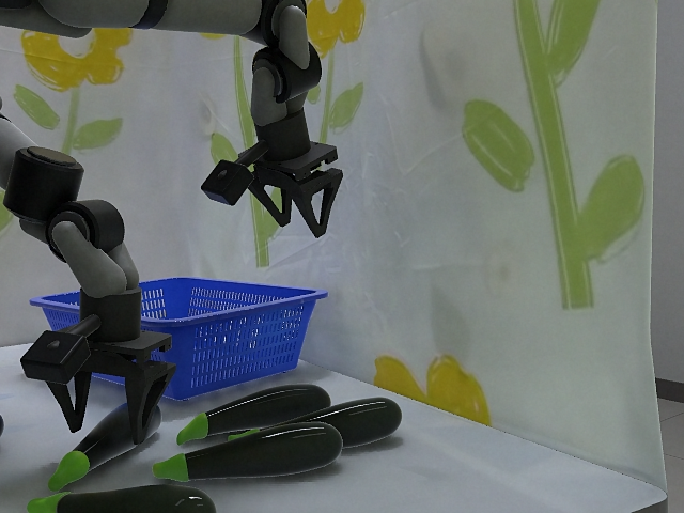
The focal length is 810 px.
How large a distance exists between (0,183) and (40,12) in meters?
0.207

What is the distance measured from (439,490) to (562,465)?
0.125 m

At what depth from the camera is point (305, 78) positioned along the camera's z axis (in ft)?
2.716

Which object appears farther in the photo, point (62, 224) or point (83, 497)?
point (62, 224)

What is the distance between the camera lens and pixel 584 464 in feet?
2.417

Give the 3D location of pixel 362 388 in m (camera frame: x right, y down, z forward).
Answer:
(0.026, 0.165, 1.018)

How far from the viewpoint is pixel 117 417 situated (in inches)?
31.43

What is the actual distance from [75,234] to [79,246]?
0.037ft

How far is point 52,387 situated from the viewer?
0.763m

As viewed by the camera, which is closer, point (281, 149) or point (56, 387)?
point (56, 387)

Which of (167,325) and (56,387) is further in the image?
(167,325)

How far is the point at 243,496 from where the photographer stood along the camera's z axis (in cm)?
69.0

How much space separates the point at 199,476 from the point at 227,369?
29.8cm

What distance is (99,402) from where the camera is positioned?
3.276ft

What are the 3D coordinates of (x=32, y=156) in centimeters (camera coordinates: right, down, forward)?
(-28.5, -9.2, 74.4)

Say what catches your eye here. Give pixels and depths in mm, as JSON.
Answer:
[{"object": "blue plastic basket", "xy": [190, 356], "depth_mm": 962}]

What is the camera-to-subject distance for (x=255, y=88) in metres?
0.824

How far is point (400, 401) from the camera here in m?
0.956
